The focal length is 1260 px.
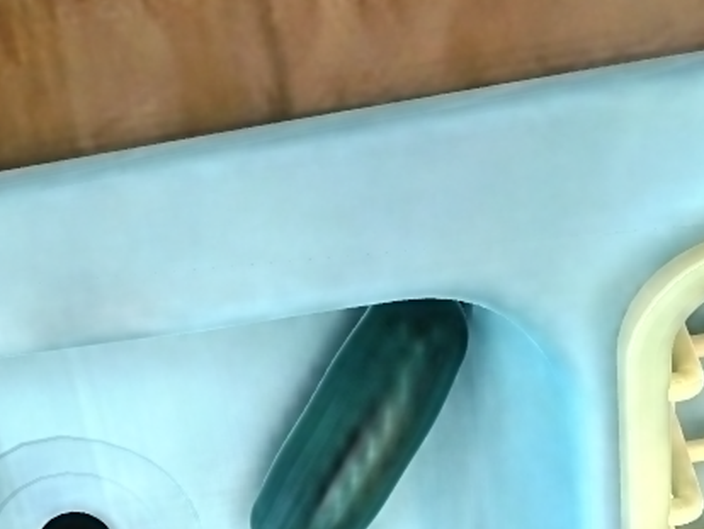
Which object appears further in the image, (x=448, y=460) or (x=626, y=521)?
(x=448, y=460)

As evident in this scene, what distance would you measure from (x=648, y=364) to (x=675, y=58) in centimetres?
4.9

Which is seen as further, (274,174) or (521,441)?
(521,441)

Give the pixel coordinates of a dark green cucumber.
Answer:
(301, 490)

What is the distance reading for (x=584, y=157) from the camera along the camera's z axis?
19.9 centimetres

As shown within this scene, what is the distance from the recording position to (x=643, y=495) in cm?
21.7

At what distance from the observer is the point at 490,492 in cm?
27.5

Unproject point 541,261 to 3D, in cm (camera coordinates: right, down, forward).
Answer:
(3.0, 0.0, 20.5)

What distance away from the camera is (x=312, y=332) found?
26.6 cm

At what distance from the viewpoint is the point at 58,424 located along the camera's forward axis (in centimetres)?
26.8

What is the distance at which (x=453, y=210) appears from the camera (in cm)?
20.0

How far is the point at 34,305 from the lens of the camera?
19.8 centimetres

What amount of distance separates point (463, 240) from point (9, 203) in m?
0.071

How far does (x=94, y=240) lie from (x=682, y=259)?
9.3 cm

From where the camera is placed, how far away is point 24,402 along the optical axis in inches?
10.44

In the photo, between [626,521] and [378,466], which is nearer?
[626,521]

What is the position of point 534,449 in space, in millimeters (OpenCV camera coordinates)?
(35, 36, 244)

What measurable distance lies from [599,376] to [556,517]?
0.131 feet
